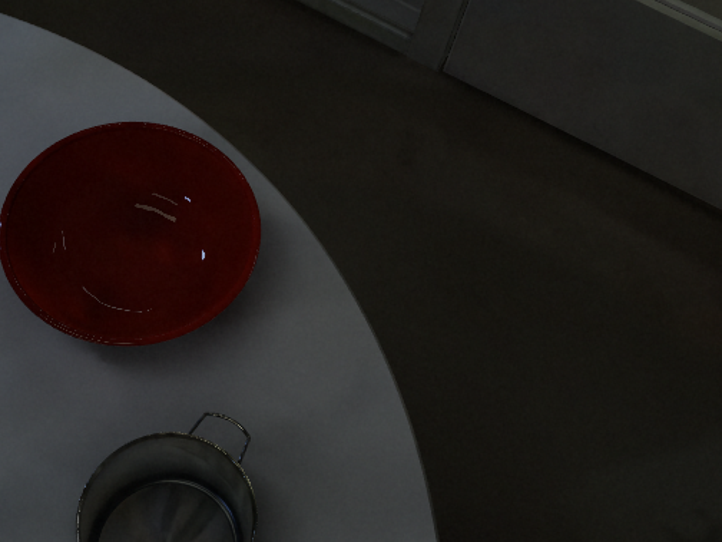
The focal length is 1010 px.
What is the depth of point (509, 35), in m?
1.675
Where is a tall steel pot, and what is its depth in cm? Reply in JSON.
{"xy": [159, 481], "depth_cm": 60.7}
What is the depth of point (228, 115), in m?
1.686
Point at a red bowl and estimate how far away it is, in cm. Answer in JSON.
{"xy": [164, 245], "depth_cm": 68.9}
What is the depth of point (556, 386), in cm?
151.4
